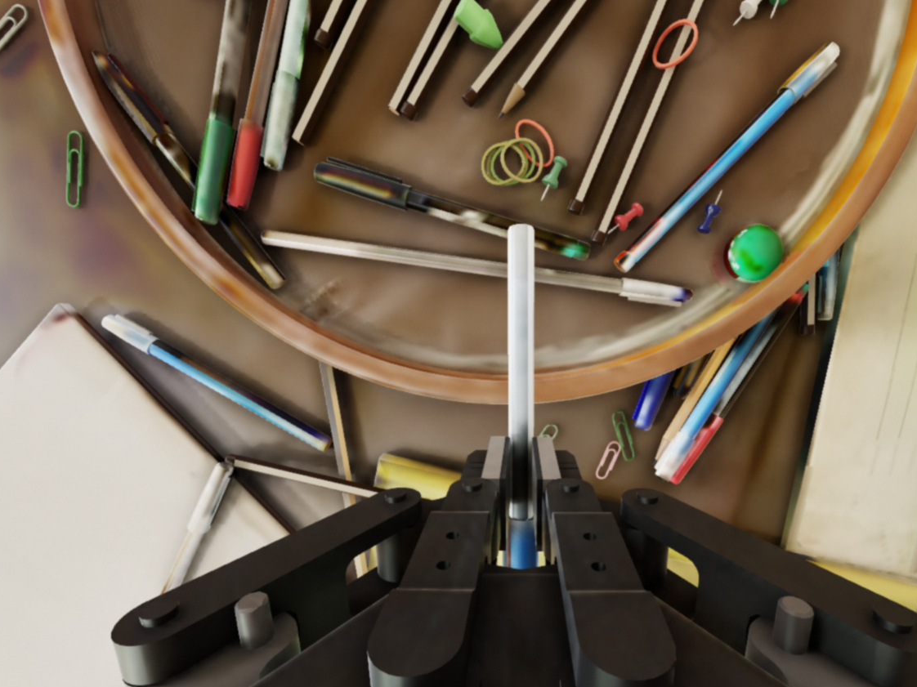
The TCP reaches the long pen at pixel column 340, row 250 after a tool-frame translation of 95 mm left, 78 mm up and 105 mm forward.
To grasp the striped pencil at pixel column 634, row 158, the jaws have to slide right.
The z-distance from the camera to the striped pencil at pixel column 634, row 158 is 231 mm.
